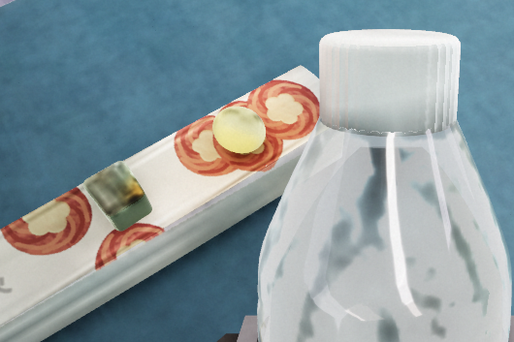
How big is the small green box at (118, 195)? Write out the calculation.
True size: about 2.7 cm
Opposite edges: (101, 170), (136, 222)
Size in the image = sqrt((136 - 101)^2 + (222 - 170)^2) = 63 px
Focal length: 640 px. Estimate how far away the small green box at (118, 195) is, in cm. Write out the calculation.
Depth = focal length * true size / size in the image = 640 * 2.7 / 63 = 27.4 cm
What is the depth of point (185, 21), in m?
0.390
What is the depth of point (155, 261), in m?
0.312
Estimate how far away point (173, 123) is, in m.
0.360
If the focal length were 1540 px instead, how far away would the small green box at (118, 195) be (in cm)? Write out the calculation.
Depth = focal length * true size / size in the image = 1540 * 2.7 / 63 = 66.0 cm
